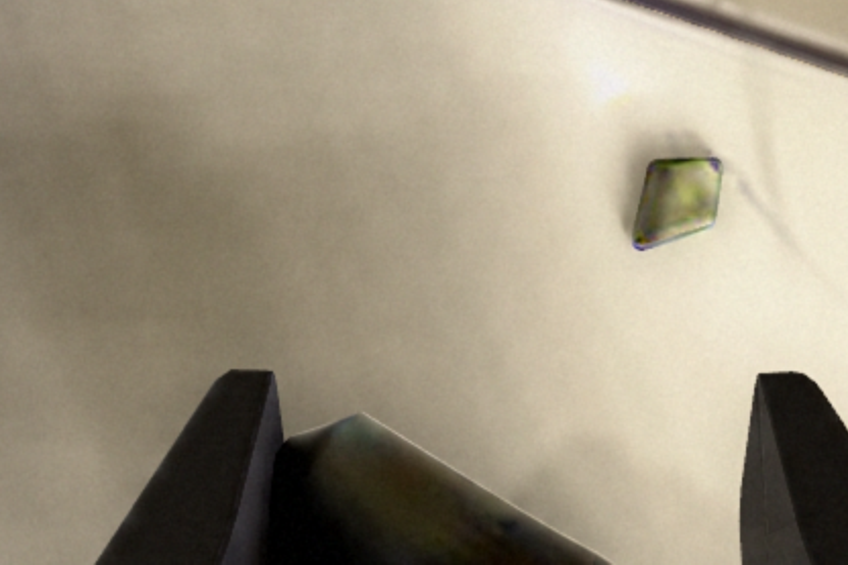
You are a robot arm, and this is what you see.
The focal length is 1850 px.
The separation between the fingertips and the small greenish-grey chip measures 42 millimeters.
